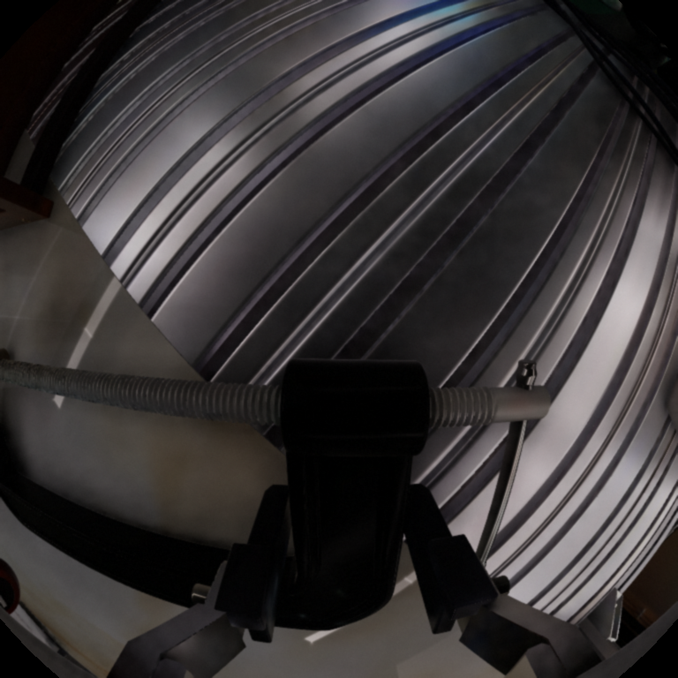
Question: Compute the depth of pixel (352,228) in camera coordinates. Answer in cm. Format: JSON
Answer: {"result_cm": 11.5}

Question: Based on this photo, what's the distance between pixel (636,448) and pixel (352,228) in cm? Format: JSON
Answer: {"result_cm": 21.2}

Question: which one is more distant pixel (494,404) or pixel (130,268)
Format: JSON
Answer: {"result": "pixel (130,268)"}

